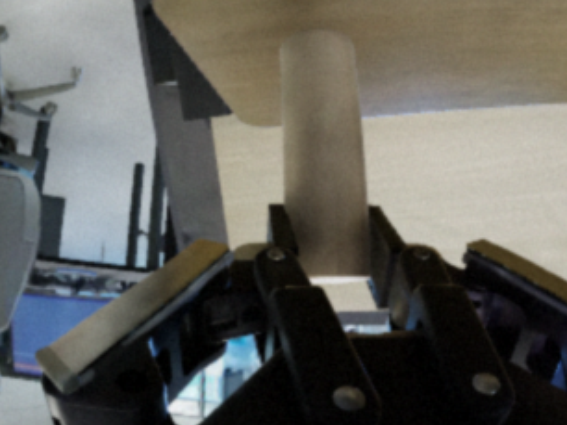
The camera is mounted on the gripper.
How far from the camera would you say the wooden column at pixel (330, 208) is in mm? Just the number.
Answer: 146
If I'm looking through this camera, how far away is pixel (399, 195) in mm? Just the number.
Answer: 312
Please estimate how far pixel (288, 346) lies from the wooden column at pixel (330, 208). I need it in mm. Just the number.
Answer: 68
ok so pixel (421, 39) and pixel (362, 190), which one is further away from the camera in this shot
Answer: pixel (421, 39)
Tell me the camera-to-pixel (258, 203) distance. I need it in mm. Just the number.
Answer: 333
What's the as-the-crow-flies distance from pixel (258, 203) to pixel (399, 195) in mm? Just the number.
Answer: 100
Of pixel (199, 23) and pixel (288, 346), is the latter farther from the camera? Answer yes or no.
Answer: no
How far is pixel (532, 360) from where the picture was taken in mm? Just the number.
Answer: 111
